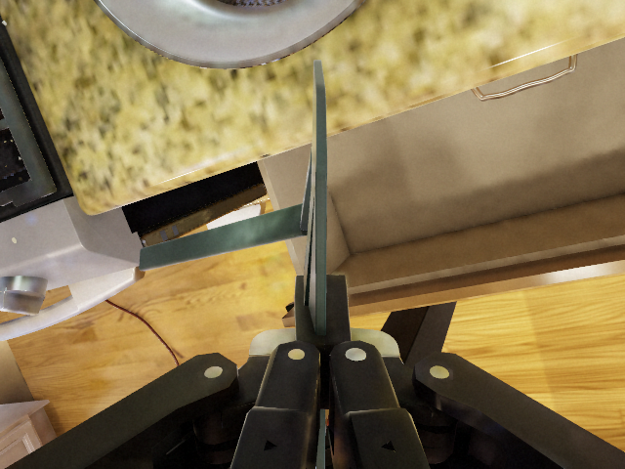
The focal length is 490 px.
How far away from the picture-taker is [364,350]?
113 mm

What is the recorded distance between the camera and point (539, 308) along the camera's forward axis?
1.211 meters

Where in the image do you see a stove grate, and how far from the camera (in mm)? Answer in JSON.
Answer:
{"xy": [17, 125], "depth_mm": 428}

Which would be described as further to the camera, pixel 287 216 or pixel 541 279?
pixel 541 279

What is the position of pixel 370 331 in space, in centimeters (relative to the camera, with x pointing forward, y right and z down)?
(12.9, 1.5, 2.6)

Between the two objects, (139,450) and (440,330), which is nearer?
(139,450)

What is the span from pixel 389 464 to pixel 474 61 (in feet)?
0.885

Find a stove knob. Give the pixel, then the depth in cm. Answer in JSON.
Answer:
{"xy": [16, 296], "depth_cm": 50.4}

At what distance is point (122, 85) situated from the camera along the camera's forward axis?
0.398m

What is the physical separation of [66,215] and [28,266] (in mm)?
79

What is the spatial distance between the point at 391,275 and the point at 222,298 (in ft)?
3.456

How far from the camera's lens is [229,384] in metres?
0.103

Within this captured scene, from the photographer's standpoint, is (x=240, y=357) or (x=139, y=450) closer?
(x=139, y=450)

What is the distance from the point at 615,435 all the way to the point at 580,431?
142.1cm

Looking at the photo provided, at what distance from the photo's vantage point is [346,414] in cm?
9.2

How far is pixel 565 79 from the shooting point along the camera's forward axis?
629 mm

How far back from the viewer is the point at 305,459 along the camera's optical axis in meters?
0.083

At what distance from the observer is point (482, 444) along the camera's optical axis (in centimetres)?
10.6

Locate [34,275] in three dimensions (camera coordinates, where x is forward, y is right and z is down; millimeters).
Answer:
(503, -286, 42)
